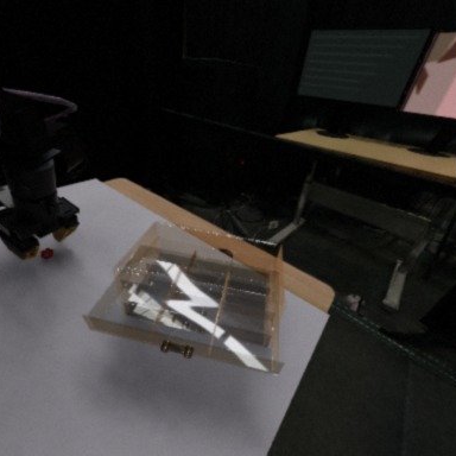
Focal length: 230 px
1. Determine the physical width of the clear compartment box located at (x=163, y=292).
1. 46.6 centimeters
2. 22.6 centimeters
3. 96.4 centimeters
2. 22.6 centimeters
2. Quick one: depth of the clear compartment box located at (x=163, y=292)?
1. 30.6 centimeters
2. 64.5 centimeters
1. 30.6 centimeters
